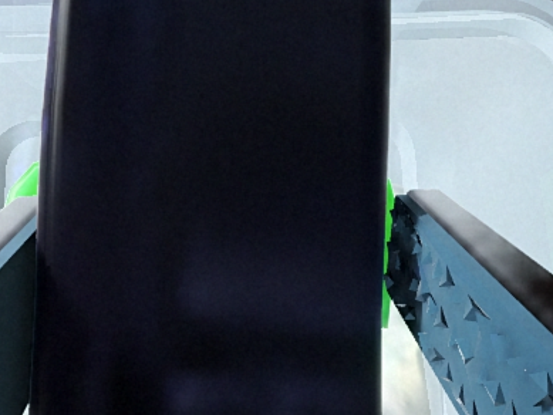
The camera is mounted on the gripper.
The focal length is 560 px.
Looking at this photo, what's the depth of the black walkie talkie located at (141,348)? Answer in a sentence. In camera coordinates, the black walkie talkie located at (141,348) has a depth of 0.068 metres.
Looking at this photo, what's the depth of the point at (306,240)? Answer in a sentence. In camera coordinates, the point at (306,240) has a depth of 0.078 metres.
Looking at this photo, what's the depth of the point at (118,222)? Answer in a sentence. In camera coordinates, the point at (118,222) has a depth of 0.072 metres.
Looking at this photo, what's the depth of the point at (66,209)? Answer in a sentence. In camera coordinates, the point at (66,209) has a depth of 0.073 metres.
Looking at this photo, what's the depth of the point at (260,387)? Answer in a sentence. In camera coordinates, the point at (260,387) has a depth of 0.071 metres.
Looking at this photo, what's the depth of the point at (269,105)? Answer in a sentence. In camera coordinates, the point at (269,105) has a depth of 0.080 metres.
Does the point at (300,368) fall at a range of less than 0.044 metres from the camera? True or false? false
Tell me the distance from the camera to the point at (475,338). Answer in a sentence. Measured from the camera, the point at (475,338) is 0.064 metres away.
